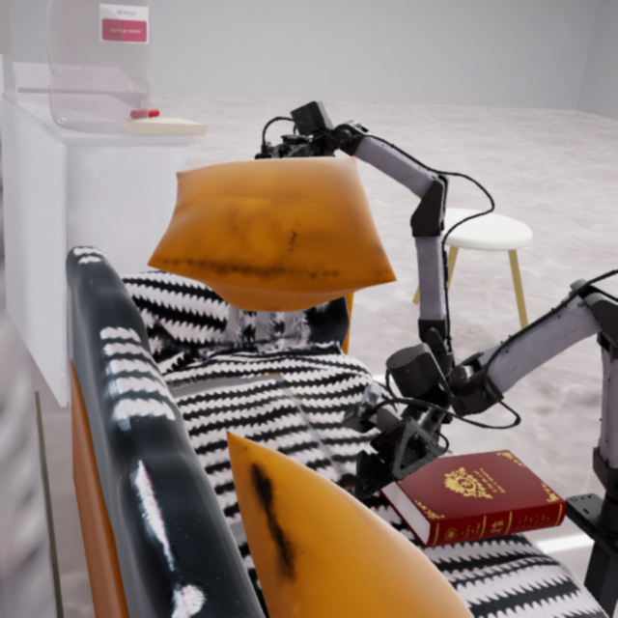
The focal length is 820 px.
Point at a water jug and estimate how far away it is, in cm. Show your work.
Pixel: (99, 48)
Edge pixels: (49, 67), (150, 67)
Size in pixels = 150 - 49 = 101 px
True size ≈ 25.9 cm
Distance from the camera = focal length × true size / size in pixels = 820 × 25.9 / 101 = 210.3 cm
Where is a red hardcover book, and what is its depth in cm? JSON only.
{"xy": [429, 504], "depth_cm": 134.9}
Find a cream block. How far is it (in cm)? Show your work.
Pixel: (148, 127)
Edge pixels: (127, 125), (206, 127)
Size in pixels = √((206 - 127)² + (127 - 125)²) = 79 px
True size ≈ 22.5 cm
Distance from the camera = focal length × true size / size in pixels = 820 × 22.5 / 79 = 233.5 cm
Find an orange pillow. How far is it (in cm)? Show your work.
Pixel: (262, 210)
Edge pixels: (160, 239), (378, 231)
Size in pixels = √((378 - 160)² + (239 - 231)²) = 218 px
True size ≈ 36.2 cm
Distance from the camera = focal length × true size / size in pixels = 820 × 36.2 / 218 = 136.2 cm
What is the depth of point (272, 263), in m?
1.282
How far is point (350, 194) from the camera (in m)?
1.459
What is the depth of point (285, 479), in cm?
99.3
